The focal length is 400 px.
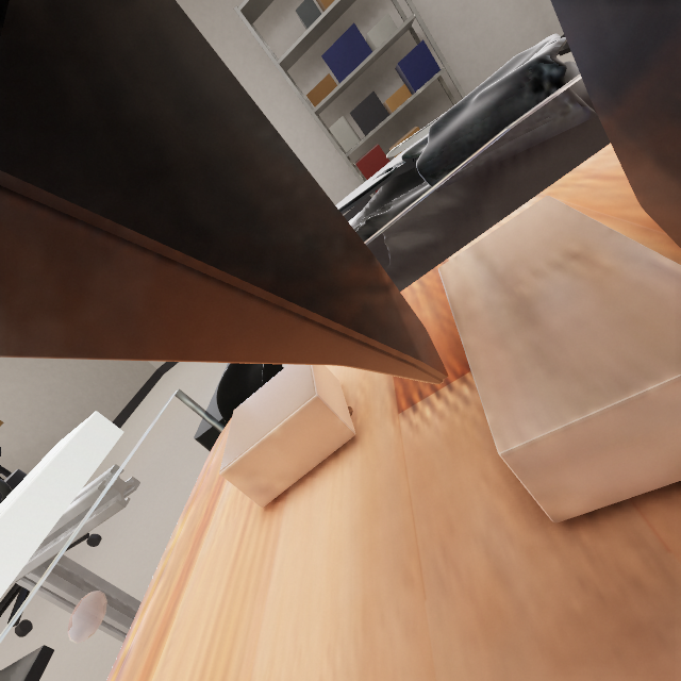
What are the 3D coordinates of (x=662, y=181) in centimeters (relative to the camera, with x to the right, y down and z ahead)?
(4.4, -2.2, 5.5)

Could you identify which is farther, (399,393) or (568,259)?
(399,393)

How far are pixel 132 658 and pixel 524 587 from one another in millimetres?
87

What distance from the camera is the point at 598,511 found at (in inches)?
1.85

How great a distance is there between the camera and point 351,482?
0.081 m

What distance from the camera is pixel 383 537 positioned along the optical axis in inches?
2.57

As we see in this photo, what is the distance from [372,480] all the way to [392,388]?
1.03 inches

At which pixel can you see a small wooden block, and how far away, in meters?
(260, 452), 0.090 meters

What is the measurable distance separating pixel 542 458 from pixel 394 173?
307 millimetres

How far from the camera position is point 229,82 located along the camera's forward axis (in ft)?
0.204

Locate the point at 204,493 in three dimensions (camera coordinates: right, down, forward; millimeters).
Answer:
(-42, 48, 125)

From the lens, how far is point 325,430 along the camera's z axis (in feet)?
0.295

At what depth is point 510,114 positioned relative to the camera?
0.209 meters

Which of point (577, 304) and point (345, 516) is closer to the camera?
point (577, 304)

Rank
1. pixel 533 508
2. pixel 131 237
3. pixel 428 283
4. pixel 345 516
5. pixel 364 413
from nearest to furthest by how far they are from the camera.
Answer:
pixel 131 237 → pixel 533 508 → pixel 345 516 → pixel 364 413 → pixel 428 283

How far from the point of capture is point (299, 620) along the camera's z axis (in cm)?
6.4

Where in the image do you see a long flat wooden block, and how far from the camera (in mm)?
(544, 298), 59 mm

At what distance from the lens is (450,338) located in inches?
3.81

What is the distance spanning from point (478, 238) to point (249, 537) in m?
0.110
